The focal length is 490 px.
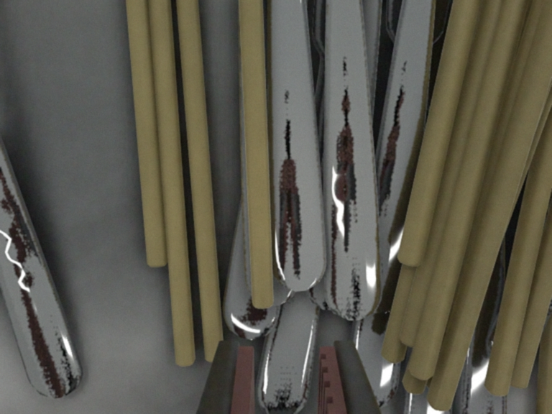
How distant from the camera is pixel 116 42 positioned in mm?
140

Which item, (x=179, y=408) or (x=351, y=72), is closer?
(x=351, y=72)

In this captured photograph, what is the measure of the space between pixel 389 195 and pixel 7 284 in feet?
0.374

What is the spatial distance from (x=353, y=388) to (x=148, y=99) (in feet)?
0.309

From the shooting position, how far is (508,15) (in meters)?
0.121

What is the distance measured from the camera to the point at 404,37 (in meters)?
0.125

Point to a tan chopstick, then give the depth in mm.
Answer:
(256, 210), 132 mm

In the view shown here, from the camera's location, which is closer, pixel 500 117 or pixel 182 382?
pixel 500 117

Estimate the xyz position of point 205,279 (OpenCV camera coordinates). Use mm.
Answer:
(-21, 22, 148)

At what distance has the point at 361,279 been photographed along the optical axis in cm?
14.3

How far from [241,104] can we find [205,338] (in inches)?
2.87

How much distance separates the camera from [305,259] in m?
0.139

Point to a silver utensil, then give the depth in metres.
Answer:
[286, 125], 0.128 metres

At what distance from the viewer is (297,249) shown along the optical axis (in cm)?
13.8

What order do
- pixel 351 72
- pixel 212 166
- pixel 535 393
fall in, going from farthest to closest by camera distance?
pixel 535 393 → pixel 212 166 → pixel 351 72

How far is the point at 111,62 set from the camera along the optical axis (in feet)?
0.462

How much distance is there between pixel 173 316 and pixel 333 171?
66mm

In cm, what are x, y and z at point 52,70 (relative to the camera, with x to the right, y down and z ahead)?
(-6.4, -3.9, 14.0)

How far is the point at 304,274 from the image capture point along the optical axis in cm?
14.0
